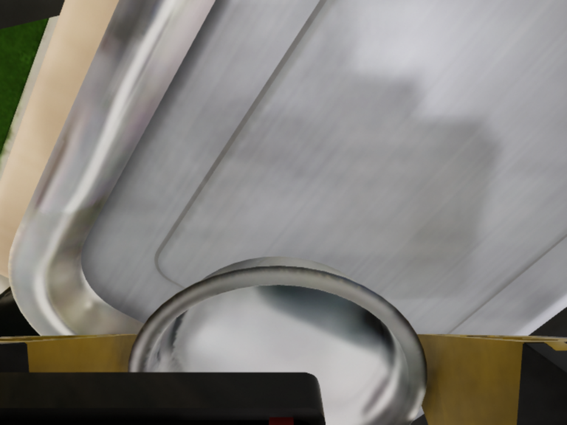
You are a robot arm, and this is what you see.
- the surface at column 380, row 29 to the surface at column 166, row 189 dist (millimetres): 82
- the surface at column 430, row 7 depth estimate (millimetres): 118
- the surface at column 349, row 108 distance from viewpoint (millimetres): 132
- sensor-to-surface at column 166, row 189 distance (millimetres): 150
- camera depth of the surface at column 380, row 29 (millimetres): 121
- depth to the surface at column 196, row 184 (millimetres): 148
